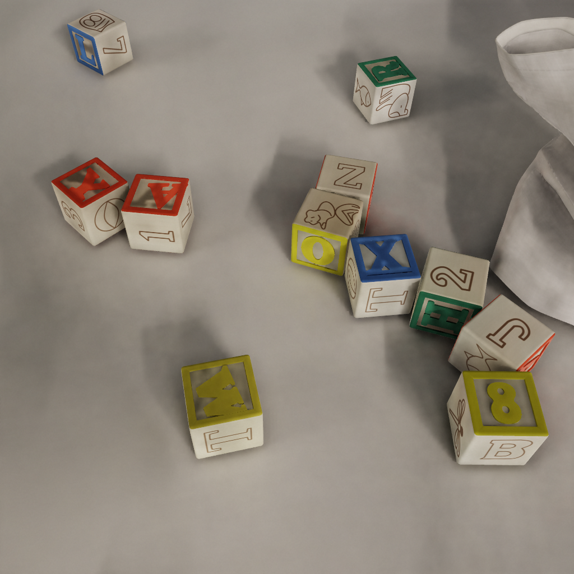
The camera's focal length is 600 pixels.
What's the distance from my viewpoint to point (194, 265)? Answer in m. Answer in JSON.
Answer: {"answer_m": 0.330}
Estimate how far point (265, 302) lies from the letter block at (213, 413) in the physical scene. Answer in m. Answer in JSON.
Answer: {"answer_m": 0.087}
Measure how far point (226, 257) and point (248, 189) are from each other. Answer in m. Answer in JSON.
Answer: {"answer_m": 0.056}
